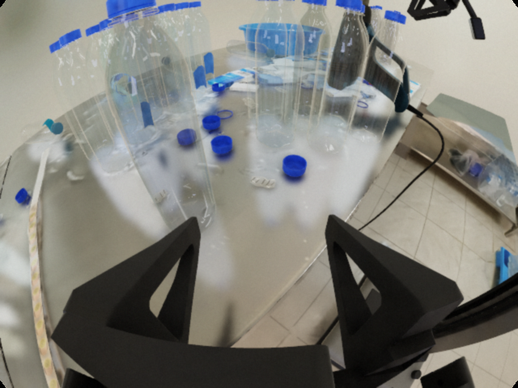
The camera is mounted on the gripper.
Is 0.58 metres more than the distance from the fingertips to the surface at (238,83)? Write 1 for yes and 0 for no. 1
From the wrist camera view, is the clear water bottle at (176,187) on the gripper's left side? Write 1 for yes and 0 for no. 1
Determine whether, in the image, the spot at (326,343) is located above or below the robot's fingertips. below
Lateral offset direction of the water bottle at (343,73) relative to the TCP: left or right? right
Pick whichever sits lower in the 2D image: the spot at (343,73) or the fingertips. the fingertips
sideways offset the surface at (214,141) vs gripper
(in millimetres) 62 millimetres left
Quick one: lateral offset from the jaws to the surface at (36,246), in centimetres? 29.5 centimetres left
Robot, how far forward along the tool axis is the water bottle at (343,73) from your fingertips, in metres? 0.148 metres
